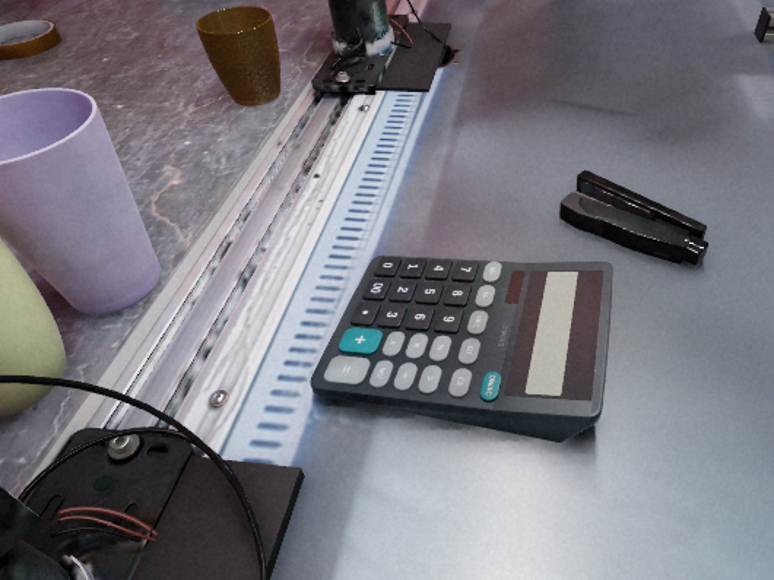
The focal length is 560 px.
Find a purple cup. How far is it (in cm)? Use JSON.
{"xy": [40, 133], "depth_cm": 35.7}
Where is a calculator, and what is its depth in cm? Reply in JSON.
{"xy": [536, 355], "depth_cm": 30.9}
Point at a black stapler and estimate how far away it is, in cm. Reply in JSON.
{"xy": [579, 208], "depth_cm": 42.1}
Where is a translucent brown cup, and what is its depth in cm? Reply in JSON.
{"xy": [250, 65], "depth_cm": 55.2}
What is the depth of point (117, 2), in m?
0.827
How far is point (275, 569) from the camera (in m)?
0.264
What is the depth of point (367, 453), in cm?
30.4
